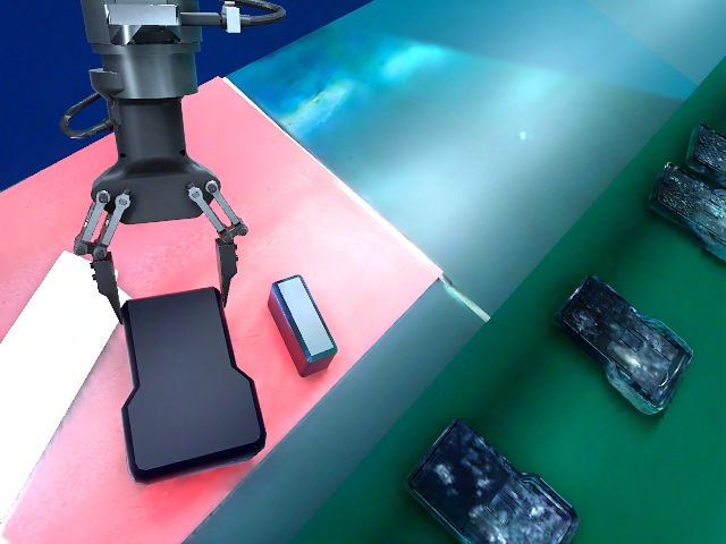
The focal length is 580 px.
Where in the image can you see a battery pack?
(283, 306)

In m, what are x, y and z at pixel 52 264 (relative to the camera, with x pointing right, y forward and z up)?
(-0.290, 0.545, 0.007)

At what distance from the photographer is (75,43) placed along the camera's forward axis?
1642 mm

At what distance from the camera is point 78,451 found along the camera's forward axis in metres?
0.476

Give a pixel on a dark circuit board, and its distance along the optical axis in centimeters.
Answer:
[501,503], 52.3 centimeters

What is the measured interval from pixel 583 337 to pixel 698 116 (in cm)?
51.8

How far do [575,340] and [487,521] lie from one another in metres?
0.230

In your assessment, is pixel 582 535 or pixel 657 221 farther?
pixel 657 221

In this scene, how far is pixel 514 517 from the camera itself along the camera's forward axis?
0.521m

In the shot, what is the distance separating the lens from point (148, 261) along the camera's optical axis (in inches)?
22.45

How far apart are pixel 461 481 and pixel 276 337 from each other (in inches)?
8.53

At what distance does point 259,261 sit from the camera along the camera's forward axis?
0.601 meters

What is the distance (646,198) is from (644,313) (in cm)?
18.6

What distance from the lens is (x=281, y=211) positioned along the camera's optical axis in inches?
25.08

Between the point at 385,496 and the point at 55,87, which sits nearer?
the point at 385,496

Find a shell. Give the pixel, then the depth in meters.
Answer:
(195, 400), 0.445 meters

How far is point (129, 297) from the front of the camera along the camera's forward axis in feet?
1.768

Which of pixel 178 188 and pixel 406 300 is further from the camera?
pixel 406 300

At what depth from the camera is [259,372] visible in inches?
21.45

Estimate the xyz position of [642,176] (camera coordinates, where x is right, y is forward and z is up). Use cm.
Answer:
(39.2, 81.9, 13.4)
